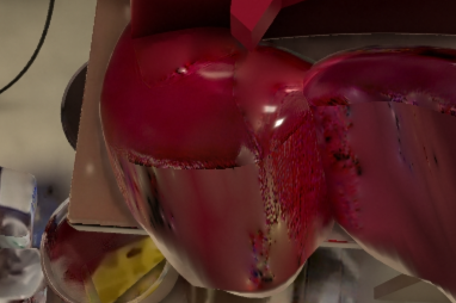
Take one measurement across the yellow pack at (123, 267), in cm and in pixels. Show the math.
Actual span ≈ 4.9 cm
Edges: (111, 250), (134, 283)
Span in pixels = sqrt((134 - 111)^2 + (283 - 250)^2) = 40 px
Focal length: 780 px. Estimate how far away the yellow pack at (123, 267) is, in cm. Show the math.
Distance = focal length * actual span / span in pixels = 780 * 4.9 / 40 = 95.6 cm
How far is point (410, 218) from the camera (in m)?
0.390
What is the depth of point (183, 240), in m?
0.393
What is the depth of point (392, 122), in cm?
37.1
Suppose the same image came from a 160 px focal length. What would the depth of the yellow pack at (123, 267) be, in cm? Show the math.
Distance = focal length * actual span / span in pixels = 160 * 4.9 / 40 = 19.6 cm
